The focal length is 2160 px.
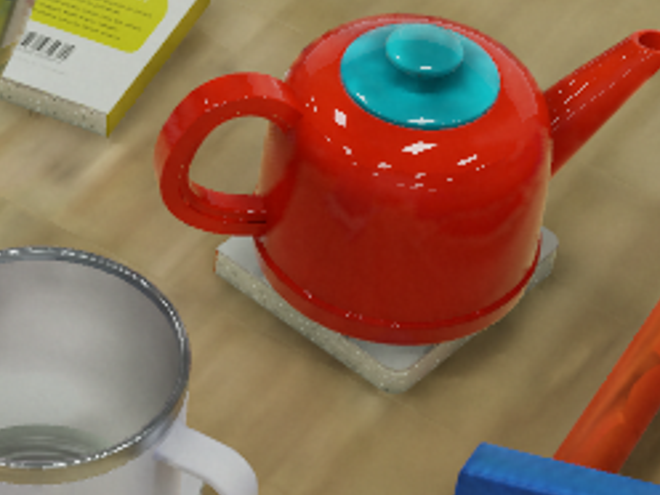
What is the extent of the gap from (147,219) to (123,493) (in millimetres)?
225

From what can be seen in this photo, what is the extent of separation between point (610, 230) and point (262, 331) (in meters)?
0.153

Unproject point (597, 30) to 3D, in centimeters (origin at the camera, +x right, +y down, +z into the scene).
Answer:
(11.7, -9.5, 94.8)

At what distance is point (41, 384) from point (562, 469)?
0.179 metres

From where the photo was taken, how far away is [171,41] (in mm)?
903

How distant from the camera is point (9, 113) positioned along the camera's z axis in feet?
2.864

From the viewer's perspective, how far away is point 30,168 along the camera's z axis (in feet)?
2.791

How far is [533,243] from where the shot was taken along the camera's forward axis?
2.579 ft

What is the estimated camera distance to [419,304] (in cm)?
76.5

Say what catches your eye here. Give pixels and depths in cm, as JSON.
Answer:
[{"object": "teal teapot lid", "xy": [384, 65], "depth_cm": 75.7}, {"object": "red teapot", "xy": [352, 235], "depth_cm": 74.8}]

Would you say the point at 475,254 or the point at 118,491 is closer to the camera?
the point at 118,491

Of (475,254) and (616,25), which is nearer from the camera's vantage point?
(475,254)

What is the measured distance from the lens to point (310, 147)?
74.6 cm

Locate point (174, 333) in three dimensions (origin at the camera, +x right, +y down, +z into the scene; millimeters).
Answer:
(-47, 26, 650)

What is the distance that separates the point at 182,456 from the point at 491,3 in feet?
1.265

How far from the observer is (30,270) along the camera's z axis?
0.670m

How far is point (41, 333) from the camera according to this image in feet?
2.264
